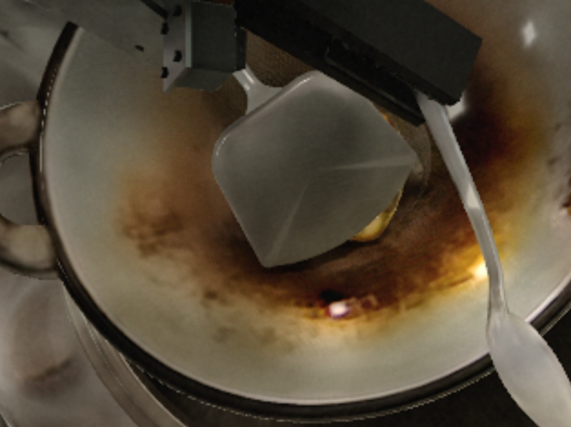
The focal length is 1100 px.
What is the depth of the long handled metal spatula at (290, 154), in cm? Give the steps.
True span ≈ 9.9 cm
Endpoints: (247, 106), (359, 231)
Span in the image = √((359 - 247)² + (231 - 106)²) = 168 px
Distance = focal length · true span / span in the image = 1100 · 9.9 / 168 = 64.8 cm
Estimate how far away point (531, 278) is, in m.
0.593
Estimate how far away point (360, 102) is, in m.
0.633
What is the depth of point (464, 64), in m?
0.403
